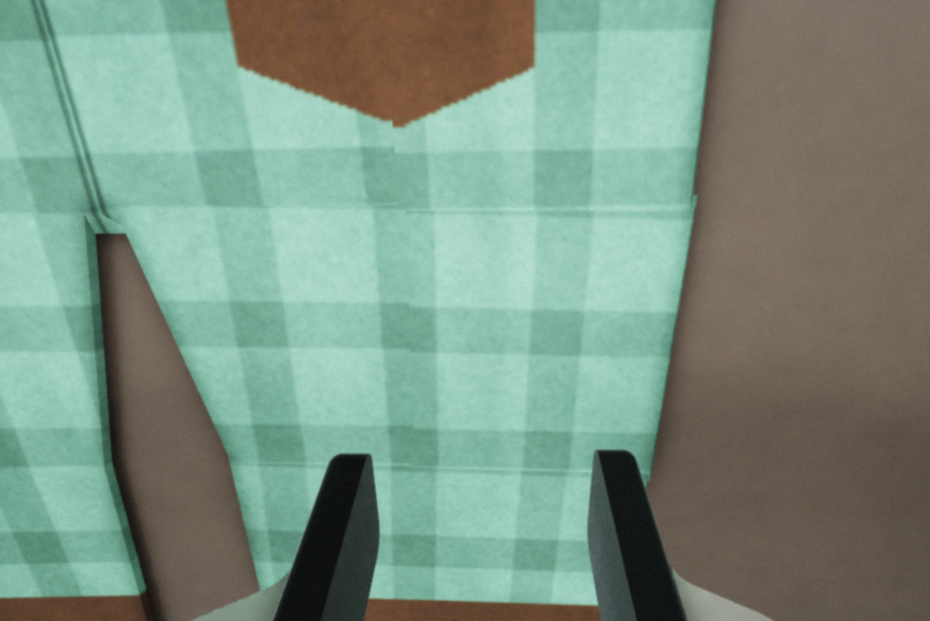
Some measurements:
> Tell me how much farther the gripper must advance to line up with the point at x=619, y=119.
around 6.4 centimeters
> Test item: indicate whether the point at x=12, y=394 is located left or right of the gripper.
left
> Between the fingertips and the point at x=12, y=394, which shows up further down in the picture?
the fingertips
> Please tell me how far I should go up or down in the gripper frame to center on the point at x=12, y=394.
down by 2.5 centimeters
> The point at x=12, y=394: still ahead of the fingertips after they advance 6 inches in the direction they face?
no
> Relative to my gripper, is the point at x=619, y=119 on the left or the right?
right
